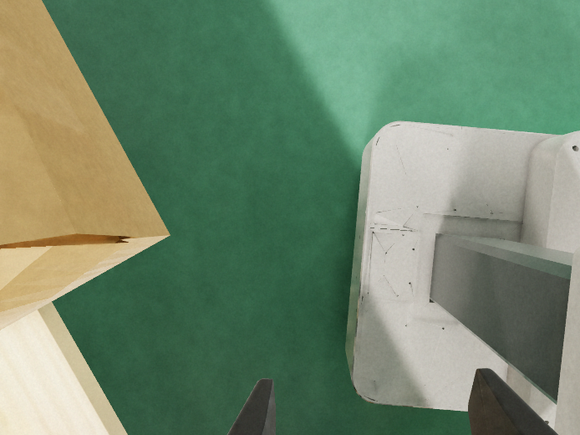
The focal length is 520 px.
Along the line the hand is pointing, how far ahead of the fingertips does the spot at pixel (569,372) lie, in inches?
7.3

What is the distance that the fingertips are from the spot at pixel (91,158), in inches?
9.5

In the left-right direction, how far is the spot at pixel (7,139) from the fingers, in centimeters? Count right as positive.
-14.6

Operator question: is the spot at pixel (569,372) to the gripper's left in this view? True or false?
false

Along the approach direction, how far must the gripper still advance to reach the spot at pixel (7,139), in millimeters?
129

